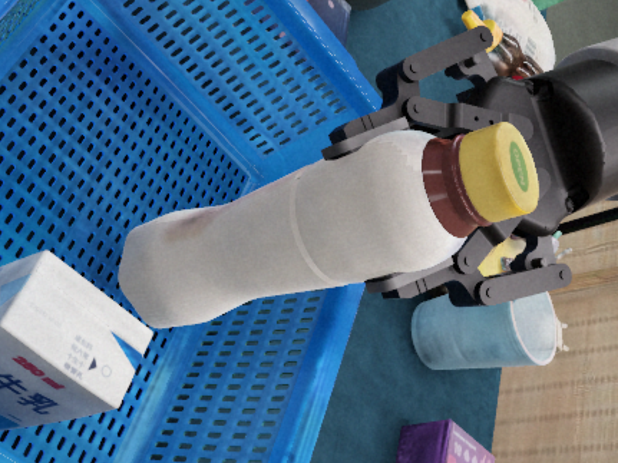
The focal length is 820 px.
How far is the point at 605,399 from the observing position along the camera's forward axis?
139.0 centimetres

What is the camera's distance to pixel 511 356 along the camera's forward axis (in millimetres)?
656

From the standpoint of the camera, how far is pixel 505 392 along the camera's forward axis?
153.7 centimetres

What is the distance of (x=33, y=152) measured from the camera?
1.540 feet

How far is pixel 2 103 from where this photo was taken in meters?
0.461

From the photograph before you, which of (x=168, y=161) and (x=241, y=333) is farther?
(x=168, y=161)

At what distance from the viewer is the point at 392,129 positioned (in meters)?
0.367

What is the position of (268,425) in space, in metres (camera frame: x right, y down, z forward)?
(-0.027, 0.131, 0.563)

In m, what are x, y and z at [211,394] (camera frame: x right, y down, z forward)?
(-0.056, 0.094, 0.478)

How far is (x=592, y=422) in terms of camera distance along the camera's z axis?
4.521 feet

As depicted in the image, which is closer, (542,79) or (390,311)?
(542,79)

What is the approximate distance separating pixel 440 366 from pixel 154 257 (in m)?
0.363

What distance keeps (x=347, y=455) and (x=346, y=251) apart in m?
0.306

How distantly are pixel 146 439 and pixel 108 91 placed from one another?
214mm

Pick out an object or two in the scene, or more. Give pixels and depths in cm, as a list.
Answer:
- white bottle (416, 221): 33.7 cm
- purple box (428, 450): 64.0 cm
- white box (32, 359): 33.3 cm

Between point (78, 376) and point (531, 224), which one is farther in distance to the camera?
point (531, 224)

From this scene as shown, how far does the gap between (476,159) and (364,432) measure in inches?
14.30

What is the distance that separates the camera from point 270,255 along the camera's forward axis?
380 mm
